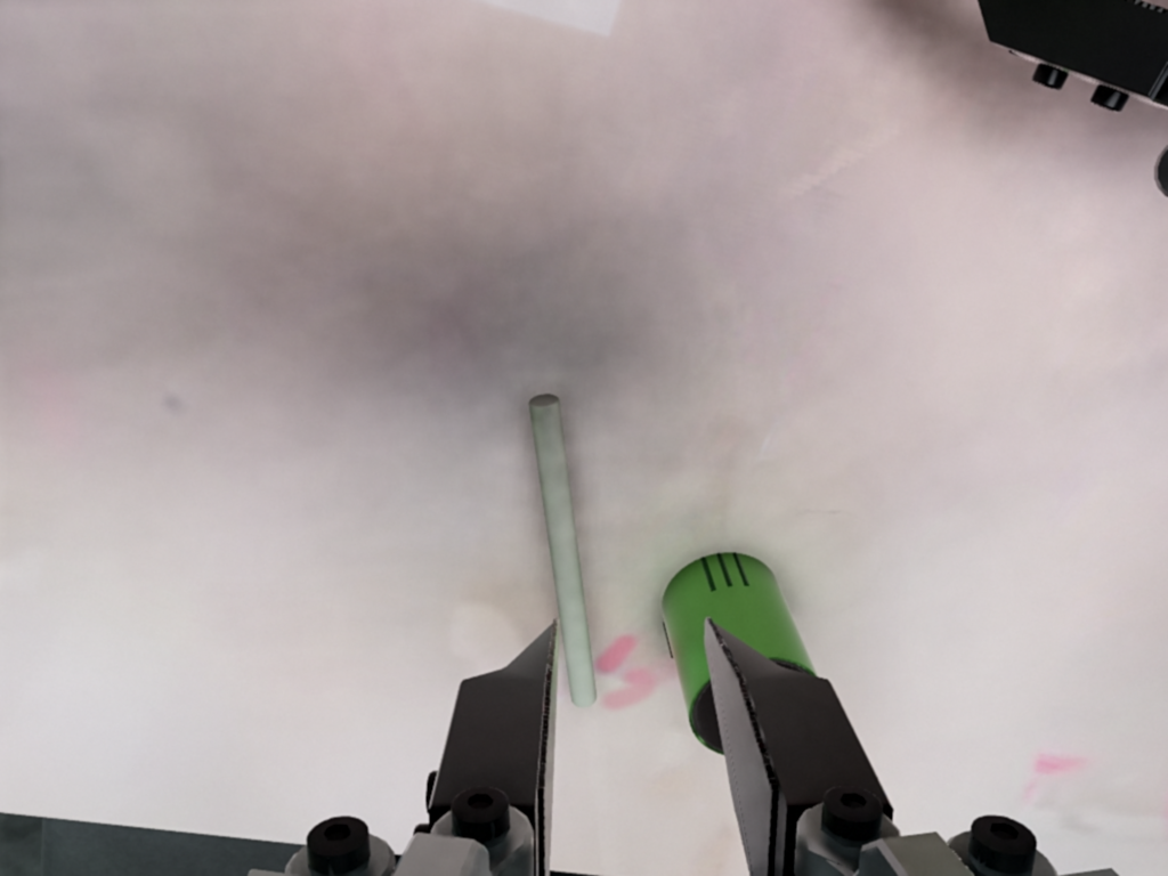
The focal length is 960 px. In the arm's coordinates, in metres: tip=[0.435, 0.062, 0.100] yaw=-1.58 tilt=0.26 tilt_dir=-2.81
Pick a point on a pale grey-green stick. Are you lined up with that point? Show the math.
Pale grey-green stick: pixel (559, 478)
Going straight down, the gripper lands at: (580, 374)
Offset right in the picture ≈ -0.007 m
Offset up in the picture ≈ -0.026 m
Picture right, in the arm's axes = (cos(yaw), sin(yaw)) = (cos(-1.58), sin(-1.58)) = (-0.009, -1.000)
Picture up, in the arm's axes = (-sin(yaw), cos(yaw)) = (1.000, -0.009)
Move = offset right · picture right + offset up · picture up = -0.007 · (-0.009, -1.000) + (-0.026) · (1.000, -0.009) = (-0.026, 0.007) m
Target = tip + move = (0.435, 0.062) + (-0.026, 0.007) = (0.409, 0.069) m
Length of the move = √((-0.026)² + 0.007²) = 0.027 m
Lined up (within 0.02 m)? 0.027 ≥ 0.02, so no
